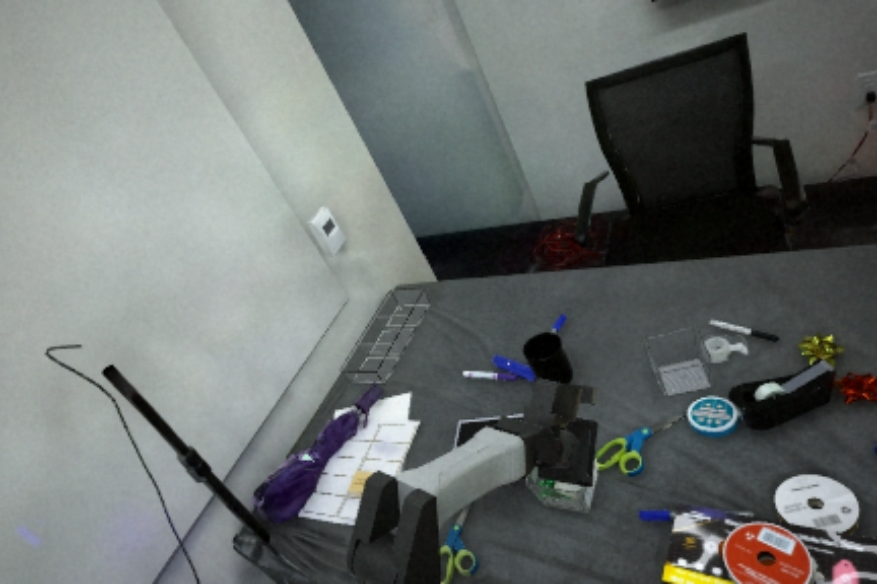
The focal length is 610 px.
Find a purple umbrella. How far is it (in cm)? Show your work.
Location: (277, 503)
Edge pixels: (262, 518), (379, 386)
Span in the image = sqrt((379 - 262)**2 + (518 - 386)**2) = 176 px
Real span ~ 42.0 cm
Distance = focal length * real span / span in the image = 610 * 42.0 / 176 = 145.6 cm
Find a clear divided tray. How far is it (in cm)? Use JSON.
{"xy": [370, 359], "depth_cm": 171.0}
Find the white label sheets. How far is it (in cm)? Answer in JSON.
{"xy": [360, 451], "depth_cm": 144.7}
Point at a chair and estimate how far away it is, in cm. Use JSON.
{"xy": [648, 130], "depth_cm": 194.0}
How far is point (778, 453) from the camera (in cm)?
99.1
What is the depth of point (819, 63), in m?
2.06
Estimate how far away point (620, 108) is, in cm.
194.6
